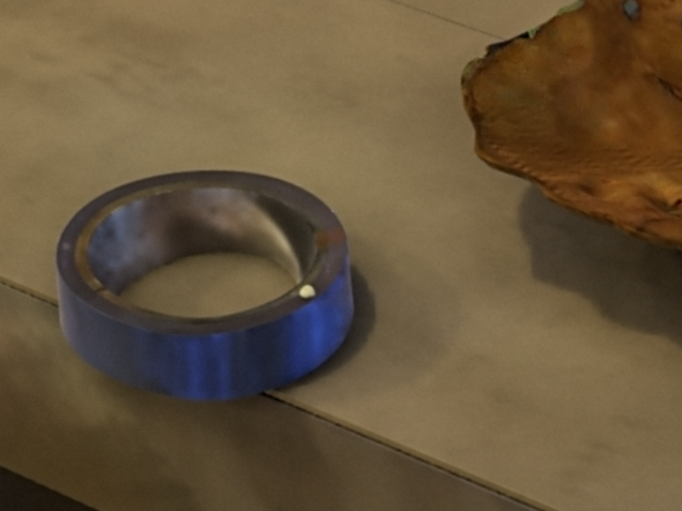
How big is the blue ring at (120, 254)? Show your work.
True span ~ 9.4 cm
Edge pixels: (58, 297), (349, 273)
Apparent span = sqrt((349 - 58)**2 + (297 - 273)**2) = 292 px
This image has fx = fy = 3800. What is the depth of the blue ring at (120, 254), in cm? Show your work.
Depth = focal length * true span / apparent span = 3800 * 9.4 / 292 = 122.3 cm
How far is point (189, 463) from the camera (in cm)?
125.7
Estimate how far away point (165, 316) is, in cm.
120.4
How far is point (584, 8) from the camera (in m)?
1.303
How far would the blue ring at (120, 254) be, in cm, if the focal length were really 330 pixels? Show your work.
Depth = focal length * true span / apparent span = 330 * 9.4 / 292 = 10.6 cm
